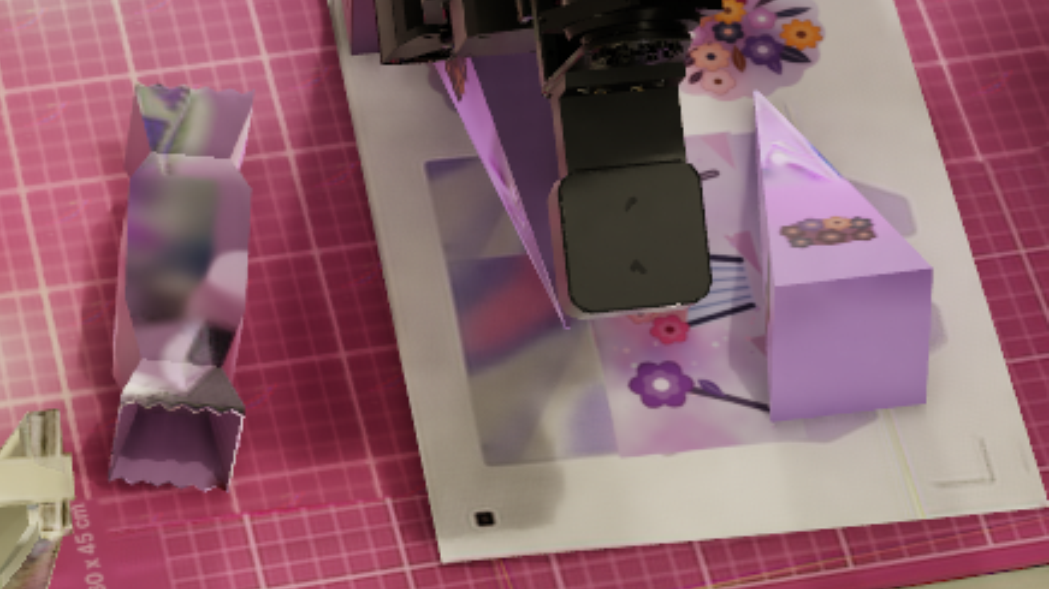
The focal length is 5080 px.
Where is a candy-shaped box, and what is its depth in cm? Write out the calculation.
Location: (193, 337)
Opposite edges: (117, 284), (244, 289)
Apparent size = √((244 - 117)² + (289 - 284)²) = 127 px
Actual size ≈ 4.4 cm
Depth = focal length · actual size / apparent size = 5080 · 4.4 / 127 = 176.0 cm
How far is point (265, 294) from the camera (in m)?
1.826
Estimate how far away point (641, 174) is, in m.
1.615
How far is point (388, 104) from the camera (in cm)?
188.5
